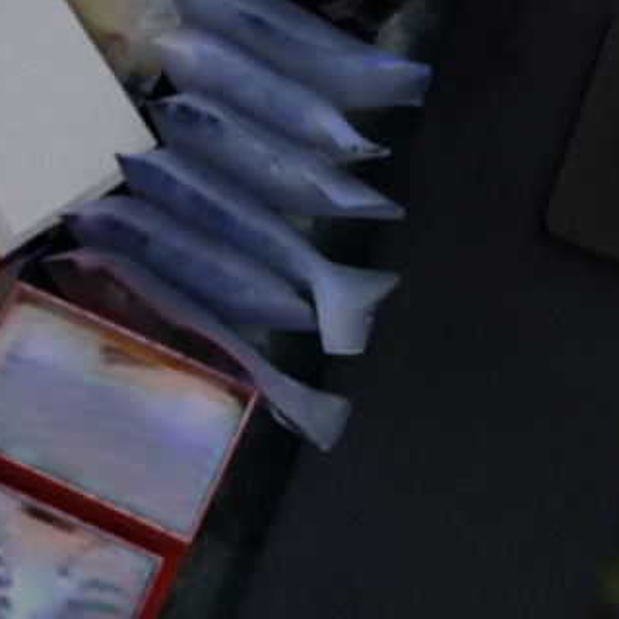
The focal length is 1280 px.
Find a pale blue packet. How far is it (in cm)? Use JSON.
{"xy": [278, 92], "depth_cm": 102.7}
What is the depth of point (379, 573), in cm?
176.0
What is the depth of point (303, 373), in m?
1.050
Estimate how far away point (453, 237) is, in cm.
191.2
